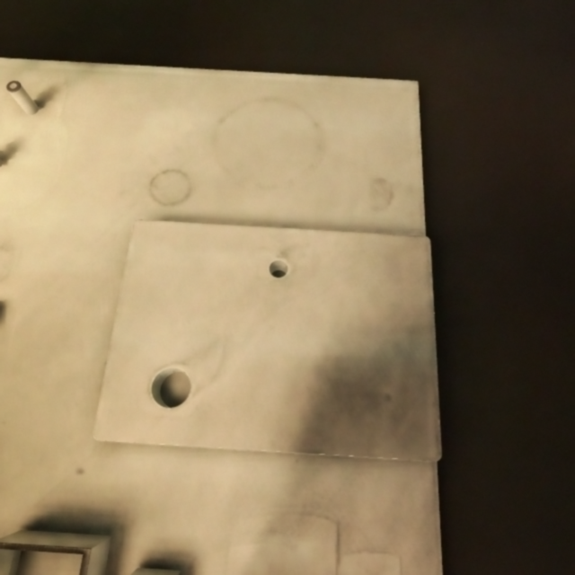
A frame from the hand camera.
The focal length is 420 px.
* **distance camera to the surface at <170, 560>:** 0.179 metres
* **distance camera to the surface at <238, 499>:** 0.187 metres
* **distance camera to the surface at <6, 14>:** 0.284 metres
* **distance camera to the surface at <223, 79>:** 0.260 metres
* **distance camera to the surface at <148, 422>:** 0.184 metres
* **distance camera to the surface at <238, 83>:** 0.260 metres
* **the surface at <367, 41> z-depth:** 0.280 metres
